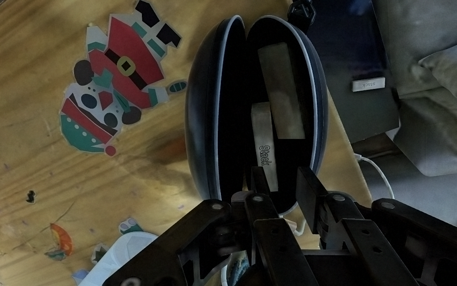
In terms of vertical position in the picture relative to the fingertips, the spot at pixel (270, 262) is further down.
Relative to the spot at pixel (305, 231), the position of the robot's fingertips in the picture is higher.
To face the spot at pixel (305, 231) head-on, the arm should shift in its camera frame down.
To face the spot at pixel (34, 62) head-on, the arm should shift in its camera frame up.
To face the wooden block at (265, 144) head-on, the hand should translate 0.1 centimeters to the left and 0.4 centimeters up.
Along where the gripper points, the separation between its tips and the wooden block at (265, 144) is 6.0 centimeters.
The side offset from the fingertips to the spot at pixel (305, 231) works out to 5.0 centimeters to the right.
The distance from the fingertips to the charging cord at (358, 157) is 27.9 centimeters.
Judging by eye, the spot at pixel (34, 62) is 26.0 centimeters from the camera.
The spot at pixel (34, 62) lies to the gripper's left.
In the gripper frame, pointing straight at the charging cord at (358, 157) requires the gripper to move down.
